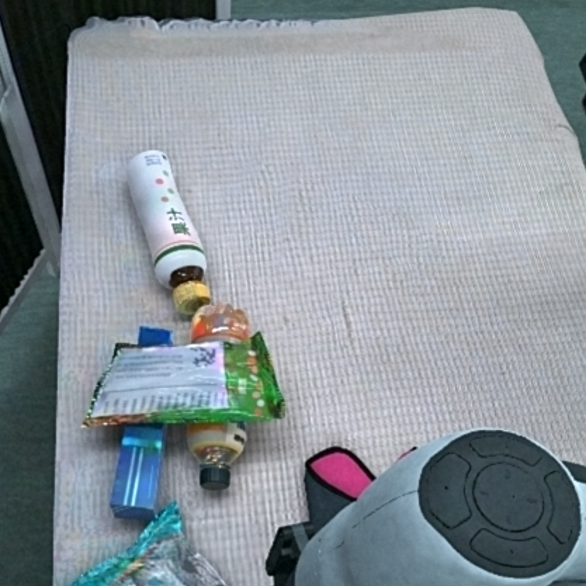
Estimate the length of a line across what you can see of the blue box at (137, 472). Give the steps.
Real size ≈ 9.6 cm
Endpoints: (132, 518), (143, 423)
Apparent size = sqrt((143 - 132)^2 + (518 - 423)^2) = 96 px
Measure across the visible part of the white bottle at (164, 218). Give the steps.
Real size ≈ 5.5 cm
Endpoints: (143, 226), (186, 211)
Apparent size = sqrt((186 - 143)^2 + (226 - 211)^2) = 46 px
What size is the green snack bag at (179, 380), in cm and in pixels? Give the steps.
Real size ≈ 18.8 cm
Endpoints: (95, 387), (275, 374)
Apparent size = sqrt((275 - 95)^2 + (387 - 374)^2) = 180 px
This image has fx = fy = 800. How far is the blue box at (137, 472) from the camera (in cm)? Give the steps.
Depth = focal length * real size / apparent size = 800 * 9.6 / 96 = 80.0 cm
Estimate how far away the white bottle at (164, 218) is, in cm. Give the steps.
Depth = focal length * real size / apparent size = 800 * 5.5 / 46 = 95.7 cm
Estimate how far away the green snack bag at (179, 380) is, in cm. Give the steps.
Depth = focal length * real size / apparent size = 800 * 18.8 / 180 = 83.6 cm
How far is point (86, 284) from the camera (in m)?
0.96
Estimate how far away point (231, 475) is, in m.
0.86
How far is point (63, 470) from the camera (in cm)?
85.1
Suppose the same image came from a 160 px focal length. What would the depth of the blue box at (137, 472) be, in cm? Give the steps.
Depth = focal length * real size / apparent size = 160 * 9.6 / 96 = 16.0 cm
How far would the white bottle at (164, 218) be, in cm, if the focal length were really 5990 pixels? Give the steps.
Depth = focal length * real size / apparent size = 5990 * 5.5 / 46 = 716.2 cm
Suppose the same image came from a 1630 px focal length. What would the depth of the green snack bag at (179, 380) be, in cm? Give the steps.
Depth = focal length * real size / apparent size = 1630 * 18.8 / 180 = 170.2 cm
